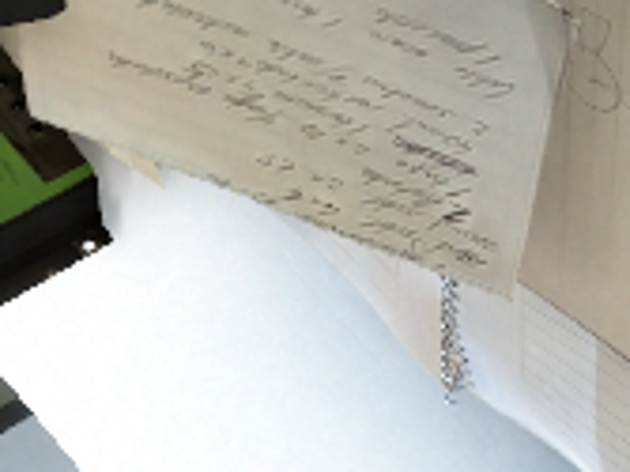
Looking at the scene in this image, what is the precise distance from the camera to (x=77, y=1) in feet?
1.265

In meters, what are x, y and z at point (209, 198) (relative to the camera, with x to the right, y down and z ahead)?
(-0.046, -0.017, 0.653)

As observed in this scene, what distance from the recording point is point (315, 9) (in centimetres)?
35.2

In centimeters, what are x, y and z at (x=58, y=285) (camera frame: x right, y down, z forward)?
(-15.7, 3.1, 92.7)

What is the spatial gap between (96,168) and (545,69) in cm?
45.7

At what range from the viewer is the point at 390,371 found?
0.592 m

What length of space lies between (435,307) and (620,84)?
170 millimetres

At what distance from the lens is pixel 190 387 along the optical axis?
82.1cm

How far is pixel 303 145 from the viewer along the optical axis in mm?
387

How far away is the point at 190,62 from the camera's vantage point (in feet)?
1.258

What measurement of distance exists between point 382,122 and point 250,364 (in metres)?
0.370

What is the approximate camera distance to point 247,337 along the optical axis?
70.7 cm

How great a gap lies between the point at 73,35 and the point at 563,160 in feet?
0.442

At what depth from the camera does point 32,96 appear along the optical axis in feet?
1.375
